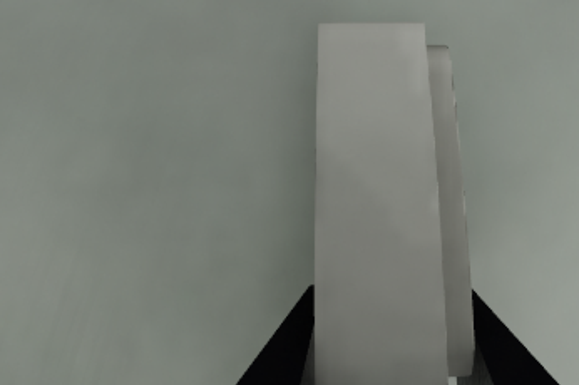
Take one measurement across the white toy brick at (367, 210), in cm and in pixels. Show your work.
Real size ≈ 2.4 cm
Edges: (314, 210), (464, 210)
Apparent size = 464 - 314 = 150 px
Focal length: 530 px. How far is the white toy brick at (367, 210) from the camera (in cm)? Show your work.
Depth = focal length · real size / apparent size = 530 · 2.4 / 150 = 8.5 cm
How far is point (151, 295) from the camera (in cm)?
15.2
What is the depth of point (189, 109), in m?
0.16
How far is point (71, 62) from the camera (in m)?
0.16
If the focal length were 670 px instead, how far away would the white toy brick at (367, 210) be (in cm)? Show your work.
Depth = focal length · real size / apparent size = 670 · 2.4 / 150 = 10.7 cm
